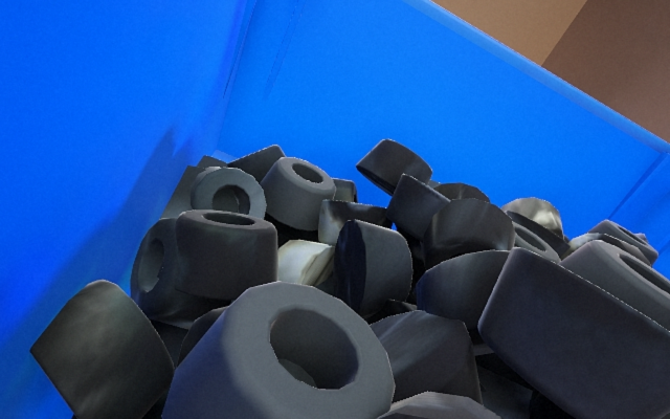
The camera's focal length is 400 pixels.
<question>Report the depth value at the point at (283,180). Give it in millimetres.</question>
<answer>105</answer>
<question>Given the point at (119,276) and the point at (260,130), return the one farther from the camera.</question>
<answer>point at (260,130)</answer>
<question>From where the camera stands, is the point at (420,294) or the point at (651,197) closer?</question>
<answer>point at (420,294)</answer>
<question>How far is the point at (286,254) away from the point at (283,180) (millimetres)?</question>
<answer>19</answer>
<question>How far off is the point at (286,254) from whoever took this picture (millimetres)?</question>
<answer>103</answer>
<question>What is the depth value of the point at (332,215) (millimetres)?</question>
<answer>104</answer>
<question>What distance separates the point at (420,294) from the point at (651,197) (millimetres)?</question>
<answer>153</answer>
